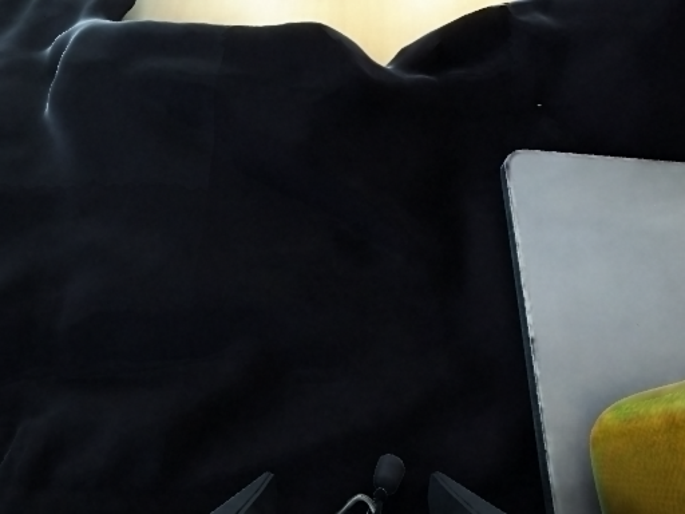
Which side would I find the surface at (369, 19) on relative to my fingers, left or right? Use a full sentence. The lateral correction needed for the surface at (369, 19) is to the right.
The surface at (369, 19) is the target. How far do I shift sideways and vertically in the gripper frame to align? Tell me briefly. You'd move 1.5 cm right and 14.2 cm up.
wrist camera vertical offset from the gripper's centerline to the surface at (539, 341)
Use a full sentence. In the gripper's frame, the surface at (539, 341) sits relative to its pointing line, up or down, at 2.9 cm up.
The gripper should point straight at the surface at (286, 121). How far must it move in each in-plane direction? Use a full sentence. The end effector points straight at the surface at (286, 121) after shifting 2.4 cm left and 9.3 cm up.
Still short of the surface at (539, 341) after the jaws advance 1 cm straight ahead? yes
